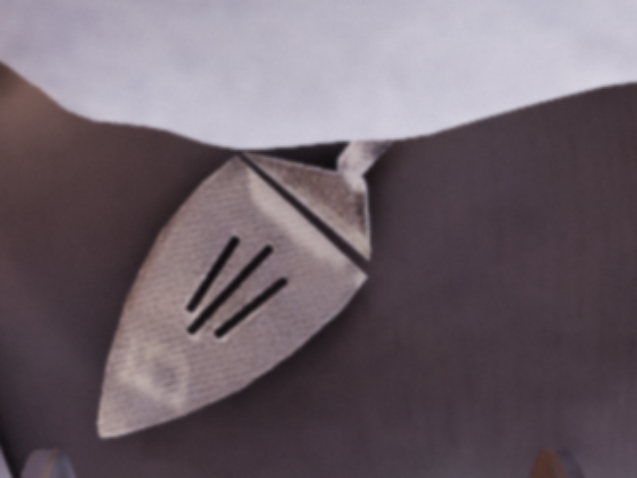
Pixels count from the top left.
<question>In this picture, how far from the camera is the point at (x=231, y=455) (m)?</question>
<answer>Somewhere near 0.198 m.</answer>
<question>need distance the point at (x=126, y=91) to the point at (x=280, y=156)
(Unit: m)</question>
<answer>That's roughly 0.124 m.</answer>
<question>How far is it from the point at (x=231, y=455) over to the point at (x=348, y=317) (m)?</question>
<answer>~0.065 m</answer>
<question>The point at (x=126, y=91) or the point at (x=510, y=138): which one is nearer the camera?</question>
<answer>Going with the point at (x=126, y=91).</answer>
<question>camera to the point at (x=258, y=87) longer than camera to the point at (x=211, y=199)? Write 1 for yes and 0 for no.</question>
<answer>0</answer>
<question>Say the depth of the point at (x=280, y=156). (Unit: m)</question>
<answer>The depth is 0.196 m.</answer>
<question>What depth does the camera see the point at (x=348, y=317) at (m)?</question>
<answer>Approximately 0.196 m.</answer>
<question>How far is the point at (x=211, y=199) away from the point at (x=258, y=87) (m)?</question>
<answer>roughly 0.117 m</answer>
